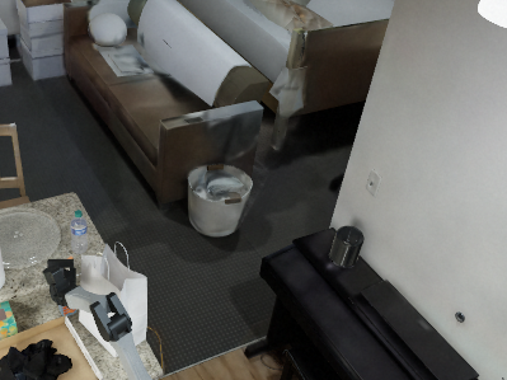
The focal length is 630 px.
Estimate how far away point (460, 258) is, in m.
2.432
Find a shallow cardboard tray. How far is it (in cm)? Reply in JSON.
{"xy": [74, 346], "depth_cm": 233.9}
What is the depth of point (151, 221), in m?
4.199
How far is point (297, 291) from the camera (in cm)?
280.6
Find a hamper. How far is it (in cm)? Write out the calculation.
Position in the image: (234, 211)
Edge pixels: (188, 200), (247, 200)
Apparent span = 247 - 188 = 59 px
Physical span ≈ 38.3 cm
Depth = focal length · physical span / apparent span = 630 · 38.3 / 59 = 409.0 cm
